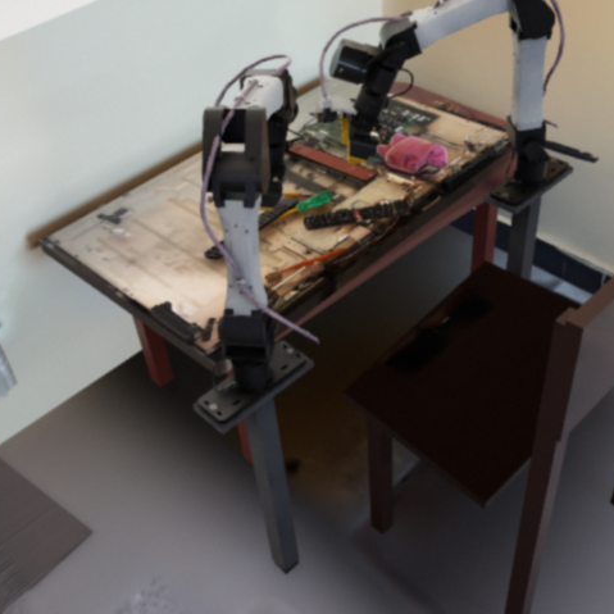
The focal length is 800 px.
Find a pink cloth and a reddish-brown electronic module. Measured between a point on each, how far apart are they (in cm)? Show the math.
Pink cloth: pixel (428, 154), depth: about 182.8 cm
Reddish-brown electronic module: pixel (305, 150), depth: about 194.2 cm
Difference across the image: about 27.7 cm
Depth difference = 194.2 - 182.8 = 11.4 cm
Total distance = sqrt(difference across the image^2 + depth difference^2) = sqrt(27.7^2 + 11.4^2) = 30.0 cm
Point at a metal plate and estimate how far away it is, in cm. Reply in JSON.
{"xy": [365, 199], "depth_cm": 177.9}
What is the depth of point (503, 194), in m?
1.70
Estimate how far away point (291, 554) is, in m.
1.73
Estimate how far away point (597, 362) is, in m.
1.14
